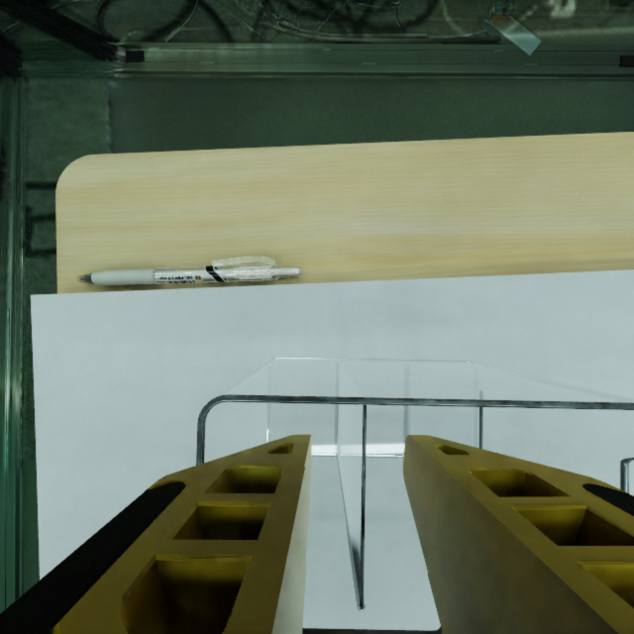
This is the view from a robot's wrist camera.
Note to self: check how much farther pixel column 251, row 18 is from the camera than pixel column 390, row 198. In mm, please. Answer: Around 656 mm, I think.
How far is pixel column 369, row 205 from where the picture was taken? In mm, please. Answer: Around 200 mm.
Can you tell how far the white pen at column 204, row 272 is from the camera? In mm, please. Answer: The depth is 188 mm.
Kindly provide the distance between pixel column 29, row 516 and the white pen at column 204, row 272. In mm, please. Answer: approx 1126 mm
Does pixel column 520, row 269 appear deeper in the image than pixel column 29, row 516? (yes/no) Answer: no
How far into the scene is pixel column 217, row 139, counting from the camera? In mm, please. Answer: 846 mm from the camera.
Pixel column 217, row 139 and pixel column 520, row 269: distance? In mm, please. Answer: Roughly 910 mm.
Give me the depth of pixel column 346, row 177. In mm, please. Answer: That's 200 mm.
